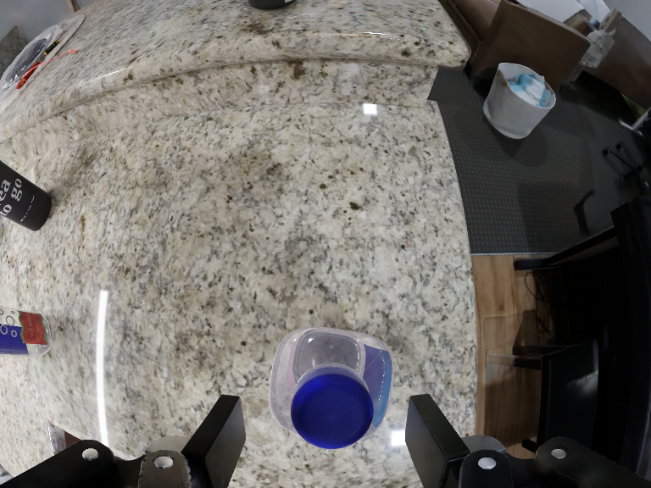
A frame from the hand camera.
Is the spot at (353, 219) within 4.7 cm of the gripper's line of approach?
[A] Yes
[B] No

B

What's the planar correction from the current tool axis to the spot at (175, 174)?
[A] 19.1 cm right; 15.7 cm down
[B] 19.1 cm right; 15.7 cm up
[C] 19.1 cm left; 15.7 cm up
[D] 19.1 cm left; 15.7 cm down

C

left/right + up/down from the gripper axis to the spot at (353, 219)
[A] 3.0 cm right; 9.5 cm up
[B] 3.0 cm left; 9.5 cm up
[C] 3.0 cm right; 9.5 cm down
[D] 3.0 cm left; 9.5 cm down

A

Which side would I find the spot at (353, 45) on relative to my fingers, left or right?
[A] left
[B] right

B

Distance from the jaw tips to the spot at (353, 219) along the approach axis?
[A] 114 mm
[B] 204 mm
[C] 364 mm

B

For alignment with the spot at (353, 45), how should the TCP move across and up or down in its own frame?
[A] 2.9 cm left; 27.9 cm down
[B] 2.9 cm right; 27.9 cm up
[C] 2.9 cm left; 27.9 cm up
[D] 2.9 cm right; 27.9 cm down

B

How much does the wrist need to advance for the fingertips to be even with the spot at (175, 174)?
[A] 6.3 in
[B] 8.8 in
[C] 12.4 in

B

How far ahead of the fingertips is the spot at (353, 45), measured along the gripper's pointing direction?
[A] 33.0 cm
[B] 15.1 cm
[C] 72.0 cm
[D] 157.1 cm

B

